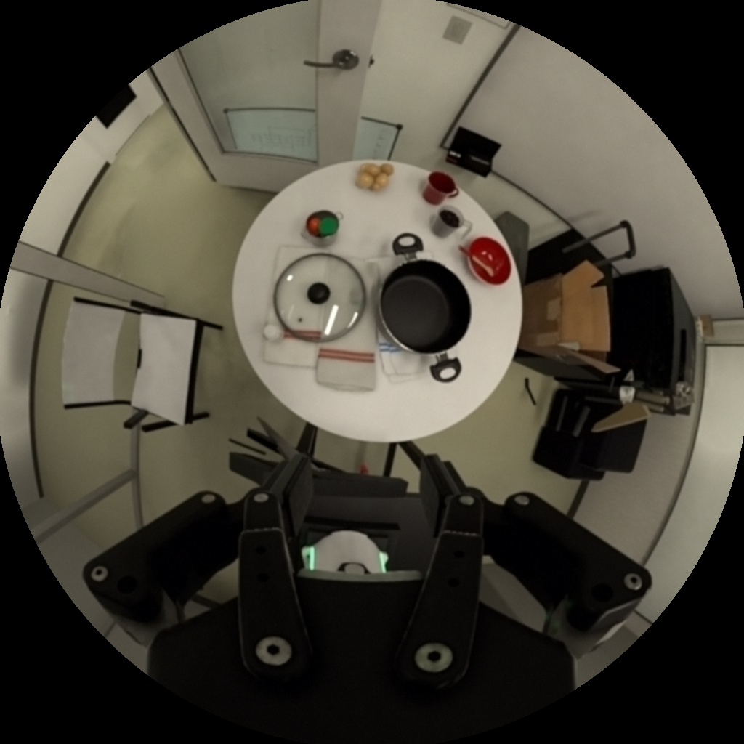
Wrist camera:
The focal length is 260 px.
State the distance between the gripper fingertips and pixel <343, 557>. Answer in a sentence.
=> That's about 40.2 centimetres.
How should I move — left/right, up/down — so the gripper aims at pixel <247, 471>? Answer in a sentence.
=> Shift it 24.7 centimetres left and 18.4 centimetres down.
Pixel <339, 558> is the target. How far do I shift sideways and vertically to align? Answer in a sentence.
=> It needs 5.7 centimetres left and 32.2 centimetres down.
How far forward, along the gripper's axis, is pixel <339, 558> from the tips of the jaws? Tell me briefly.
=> 23.5 centimetres along the approach axis.
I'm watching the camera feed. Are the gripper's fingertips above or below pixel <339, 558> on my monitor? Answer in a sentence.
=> The gripper's fingertips appear above pixel <339, 558> in the shot.
